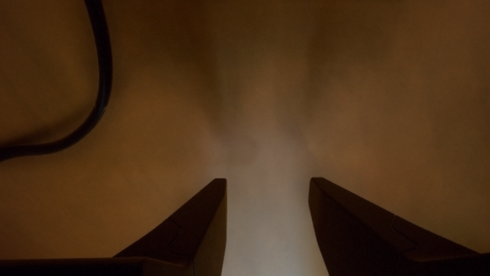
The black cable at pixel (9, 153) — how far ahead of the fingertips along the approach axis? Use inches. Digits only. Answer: 0.5
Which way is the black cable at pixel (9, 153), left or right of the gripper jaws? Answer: left
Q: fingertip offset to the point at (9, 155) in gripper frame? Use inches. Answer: 3.7 to the left, then 0.4 up, then 0.5 forward
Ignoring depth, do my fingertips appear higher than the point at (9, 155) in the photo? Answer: no
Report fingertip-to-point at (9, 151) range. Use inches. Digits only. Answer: 3.7
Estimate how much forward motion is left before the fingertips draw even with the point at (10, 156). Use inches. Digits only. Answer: 0.5
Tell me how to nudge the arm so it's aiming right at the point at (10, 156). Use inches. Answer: 3.7 to the left, then 0.4 up
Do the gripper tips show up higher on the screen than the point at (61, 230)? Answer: yes
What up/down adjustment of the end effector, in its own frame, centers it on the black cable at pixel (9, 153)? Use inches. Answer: 0.4 up
